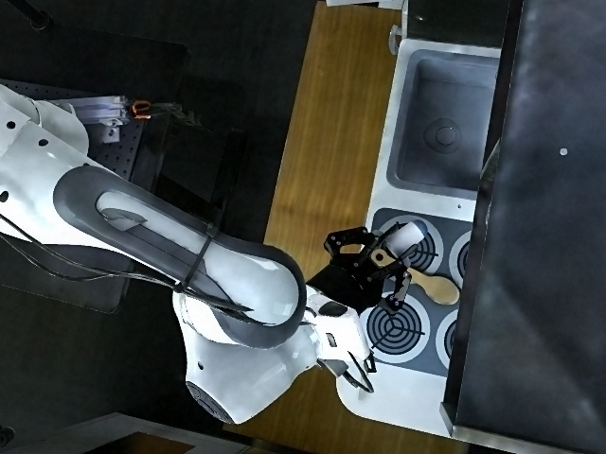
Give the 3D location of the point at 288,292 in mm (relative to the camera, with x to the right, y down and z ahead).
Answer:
(-14, 63, 558)

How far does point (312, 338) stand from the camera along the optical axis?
66.6 centimetres

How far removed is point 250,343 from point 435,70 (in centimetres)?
70.9

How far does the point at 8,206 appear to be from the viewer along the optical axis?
513mm

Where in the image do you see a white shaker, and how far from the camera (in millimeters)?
(403, 241), 798 millimeters

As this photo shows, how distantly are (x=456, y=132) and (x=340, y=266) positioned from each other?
45.4 cm

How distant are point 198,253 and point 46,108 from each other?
72.8 centimetres

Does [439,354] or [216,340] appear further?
[439,354]

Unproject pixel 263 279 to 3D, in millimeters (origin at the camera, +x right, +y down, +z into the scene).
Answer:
(-37, 49, 547)

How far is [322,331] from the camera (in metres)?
0.66

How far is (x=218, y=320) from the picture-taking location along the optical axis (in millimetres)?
552

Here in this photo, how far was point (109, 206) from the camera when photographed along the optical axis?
1.681 ft

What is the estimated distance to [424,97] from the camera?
1.09 meters

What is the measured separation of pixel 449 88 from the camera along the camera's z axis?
1.09m

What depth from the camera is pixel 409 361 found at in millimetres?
958

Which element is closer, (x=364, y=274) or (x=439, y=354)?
(x=364, y=274)

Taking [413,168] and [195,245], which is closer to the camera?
[195,245]

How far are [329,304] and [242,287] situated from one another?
0.516ft
